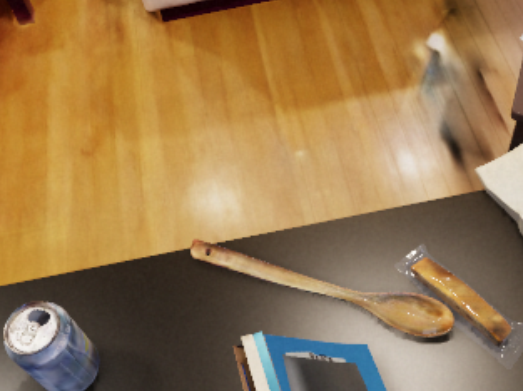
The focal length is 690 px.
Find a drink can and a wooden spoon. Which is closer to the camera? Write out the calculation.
Drink can: at (59, 350), depth ≈ 65.8 cm
Wooden spoon: at (388, 309), depth ≈ 75.1 cm
Depths: 65.8 < 75.1
Closer: drink can
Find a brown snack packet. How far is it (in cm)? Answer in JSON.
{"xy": [487, 319], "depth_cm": 71.4}
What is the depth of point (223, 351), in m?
0.751
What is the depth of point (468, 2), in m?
2.075
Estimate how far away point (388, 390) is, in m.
0.709
